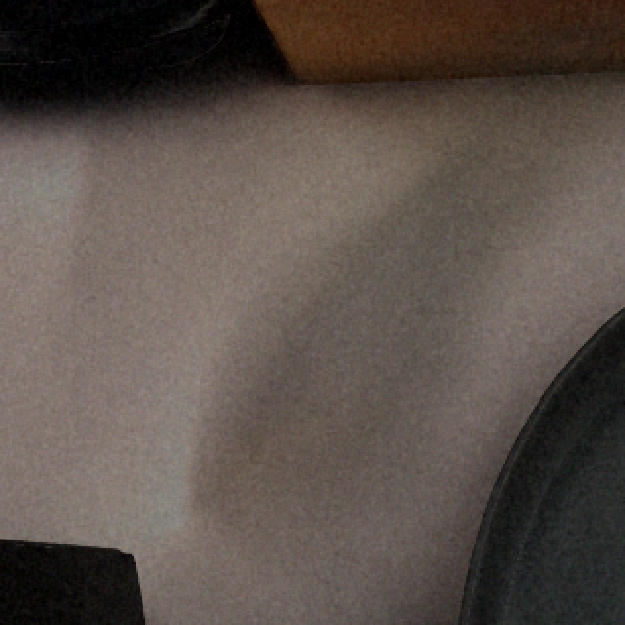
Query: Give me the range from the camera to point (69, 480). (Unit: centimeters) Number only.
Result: 23.1
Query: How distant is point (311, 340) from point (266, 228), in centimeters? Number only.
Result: 4.4
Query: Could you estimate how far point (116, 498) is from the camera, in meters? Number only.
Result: 0.227
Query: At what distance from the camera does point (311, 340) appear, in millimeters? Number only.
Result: 245
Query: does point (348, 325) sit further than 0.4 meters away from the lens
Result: No.
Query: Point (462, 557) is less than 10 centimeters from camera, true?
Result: No.
